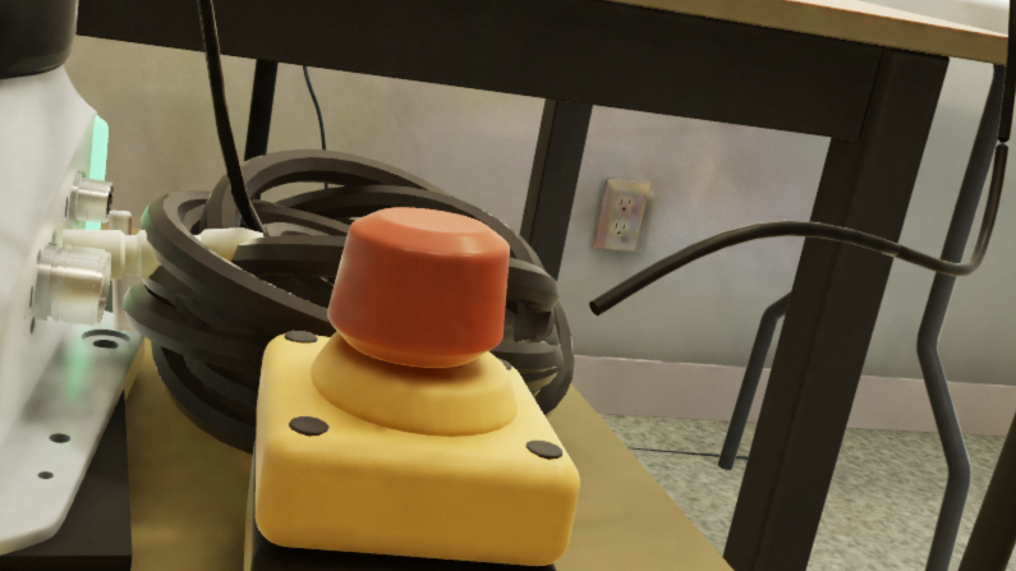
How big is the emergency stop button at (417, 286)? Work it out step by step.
True span ≈ 4.2 cm
Endpoints: (335, 279), (505, 295)
Apparent span = √((505 − 335)² + (295 − 279)²) = 171 px
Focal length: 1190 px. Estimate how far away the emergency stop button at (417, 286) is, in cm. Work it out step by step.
Depth = focal length × true span ÷ apparent span = 1190 × 4.2 ÷ 171 = 29.2 cm
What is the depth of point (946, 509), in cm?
131.0
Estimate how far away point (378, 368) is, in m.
0.285
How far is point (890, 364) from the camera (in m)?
2.076
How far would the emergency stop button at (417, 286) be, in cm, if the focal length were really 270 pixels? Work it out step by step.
Depth = focal length × true span ÷ apparent span = 270 × 4.2 ÷ 171 = 6.6 cm
